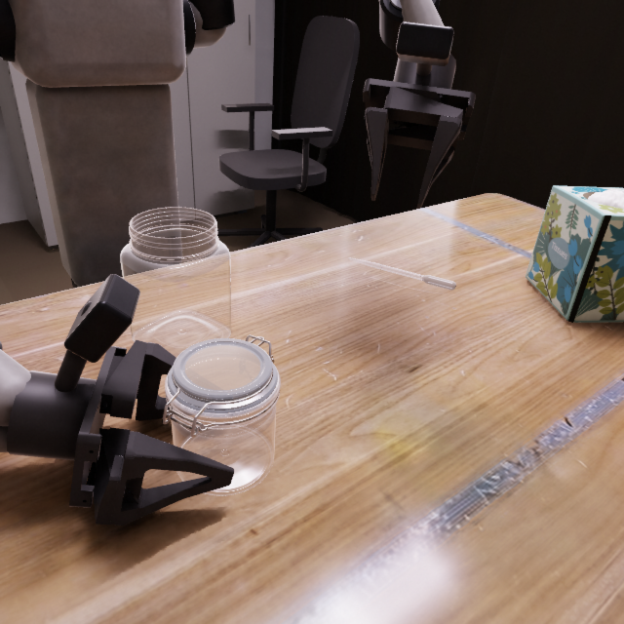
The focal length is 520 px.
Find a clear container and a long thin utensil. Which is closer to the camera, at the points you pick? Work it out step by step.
Clear container: at (204, 387), depth ≈ 34.0 cm
Long thin utensil: at (436, 280), depth ≈ 67.5 cm
Depths: 34.0 < 67.5
Closer to the camera: clear container
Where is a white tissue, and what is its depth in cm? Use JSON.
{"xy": [613, 196], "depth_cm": 59.1}
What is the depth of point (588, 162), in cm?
204.0
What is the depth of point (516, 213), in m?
0.952
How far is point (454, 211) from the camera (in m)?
0.940
